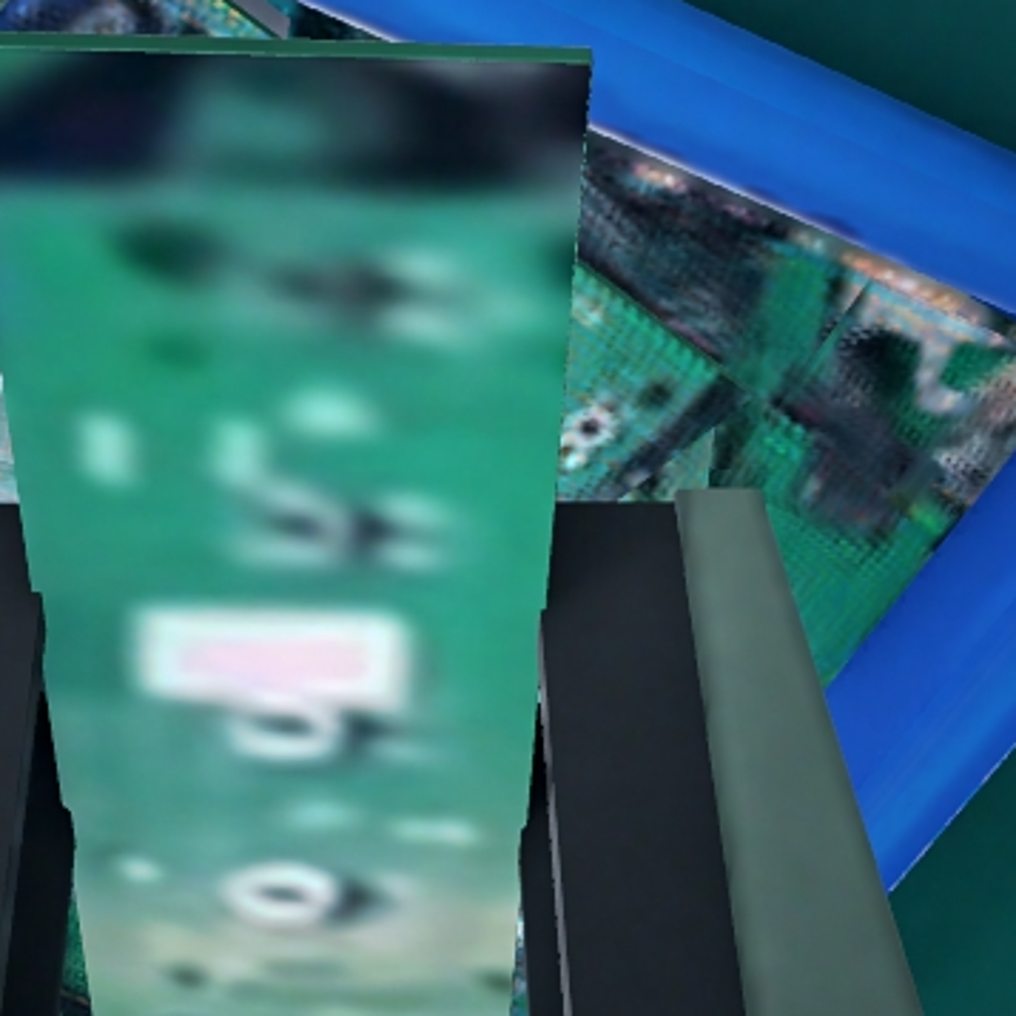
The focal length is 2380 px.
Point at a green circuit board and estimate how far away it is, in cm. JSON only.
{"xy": [300, 288], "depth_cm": 10.5}
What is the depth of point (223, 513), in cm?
11.5
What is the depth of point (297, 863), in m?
0.136
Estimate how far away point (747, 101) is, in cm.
22.5
